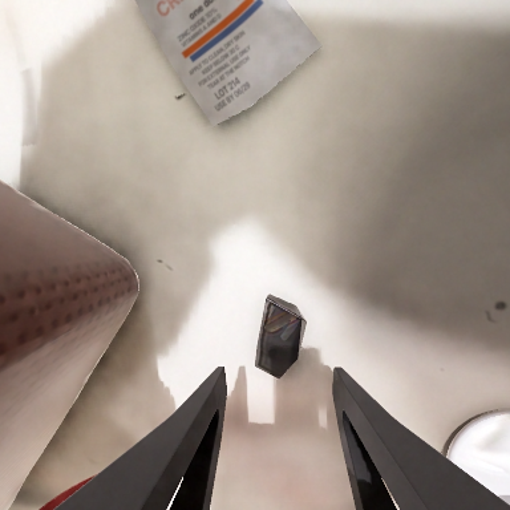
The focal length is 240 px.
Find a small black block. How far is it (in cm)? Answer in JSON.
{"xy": [279, 312], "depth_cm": 12.6}
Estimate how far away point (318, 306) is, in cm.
13.3
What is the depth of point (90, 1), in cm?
13.0
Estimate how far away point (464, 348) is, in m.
0.12
